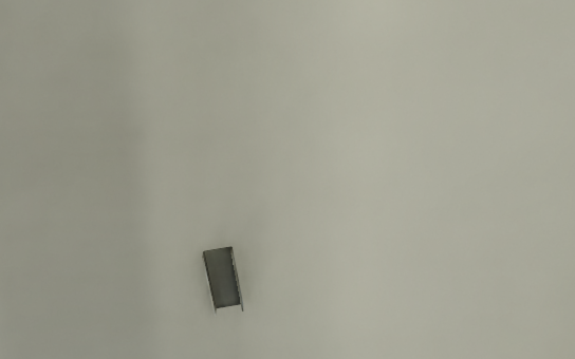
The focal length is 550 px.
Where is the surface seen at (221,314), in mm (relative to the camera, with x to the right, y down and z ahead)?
(-22, 44, 182)

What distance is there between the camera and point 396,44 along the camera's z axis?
15.9 centimetres

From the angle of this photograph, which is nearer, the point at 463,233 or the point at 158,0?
the point at 158,0

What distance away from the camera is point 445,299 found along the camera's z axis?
0.188 m

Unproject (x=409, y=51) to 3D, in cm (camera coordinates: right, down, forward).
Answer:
(3.5, -3.7, 16.0)

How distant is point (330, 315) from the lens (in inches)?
7.32

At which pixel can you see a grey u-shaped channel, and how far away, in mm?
[214,261], 175 mm

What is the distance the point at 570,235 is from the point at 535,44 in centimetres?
6.5

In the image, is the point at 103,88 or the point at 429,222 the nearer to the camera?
the point at 103,88

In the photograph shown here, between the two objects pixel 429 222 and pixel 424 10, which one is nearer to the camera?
pixel 424 10

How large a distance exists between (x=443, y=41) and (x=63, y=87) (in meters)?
0.109

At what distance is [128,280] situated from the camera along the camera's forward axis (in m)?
0.175

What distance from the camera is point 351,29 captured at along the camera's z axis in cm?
15.6

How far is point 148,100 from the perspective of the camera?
157 millimetres

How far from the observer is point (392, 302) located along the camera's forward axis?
0.187 metres

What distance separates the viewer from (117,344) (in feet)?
0.599

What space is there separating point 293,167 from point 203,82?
0.037 m

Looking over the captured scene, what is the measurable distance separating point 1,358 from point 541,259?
182 millimetres
